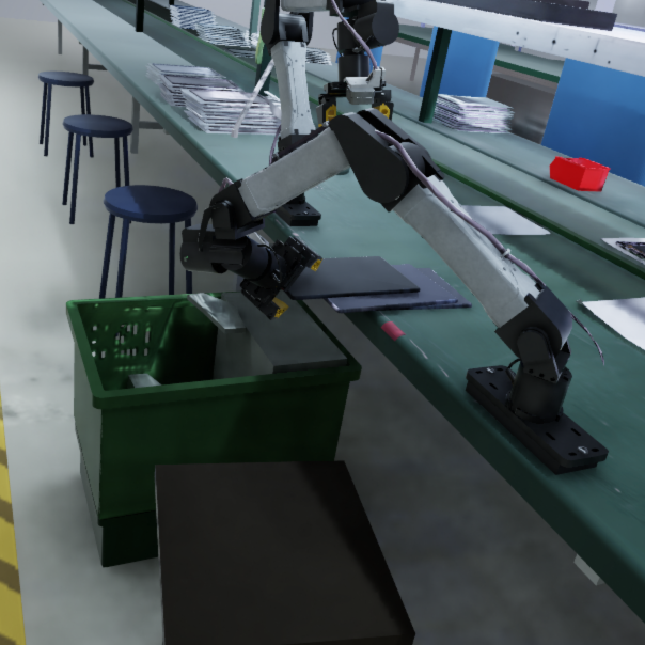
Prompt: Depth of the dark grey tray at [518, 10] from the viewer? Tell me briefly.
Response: Depth: 1.40 meters.

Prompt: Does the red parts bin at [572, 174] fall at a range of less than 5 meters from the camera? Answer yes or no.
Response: yes

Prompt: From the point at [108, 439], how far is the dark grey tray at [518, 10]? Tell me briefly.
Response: Around 1.15 meters, point to point.

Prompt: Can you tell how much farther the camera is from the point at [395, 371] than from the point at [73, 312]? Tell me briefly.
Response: It's 0.92 meters farther away.

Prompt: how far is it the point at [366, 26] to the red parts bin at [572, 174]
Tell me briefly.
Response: Approximately 1.19 meters.

